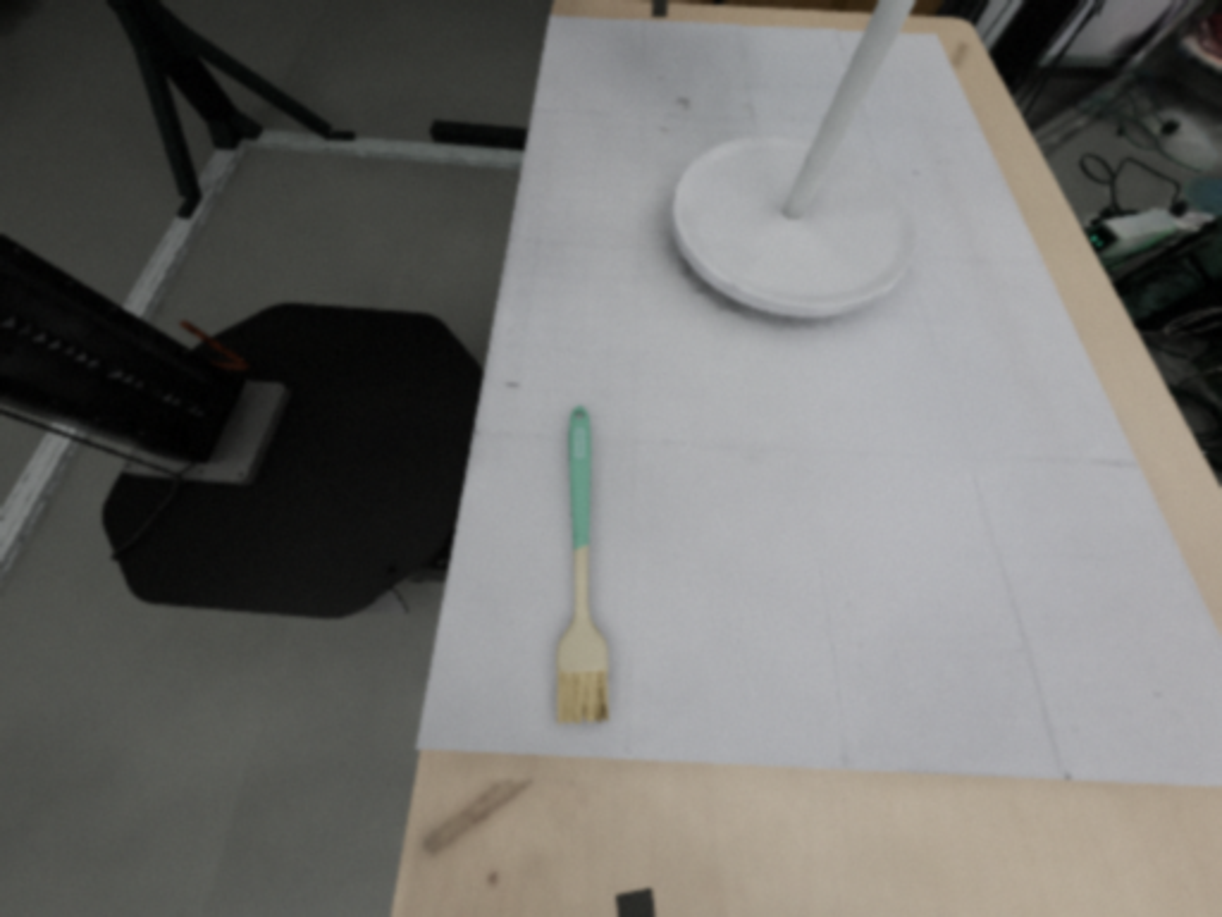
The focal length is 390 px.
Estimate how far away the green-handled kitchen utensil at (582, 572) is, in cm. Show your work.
Physical size ≈ 19.6 cm
Edge pixels: (582, 408), (582, 715)
Apparent size = 715 - 408 = 307 px
Depth = focal length · physical size / apparent size = 390 · 19.6 / 307 = 24.9 cm
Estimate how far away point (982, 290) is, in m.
0.346
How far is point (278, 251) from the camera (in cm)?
116.3
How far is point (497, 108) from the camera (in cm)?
142.5
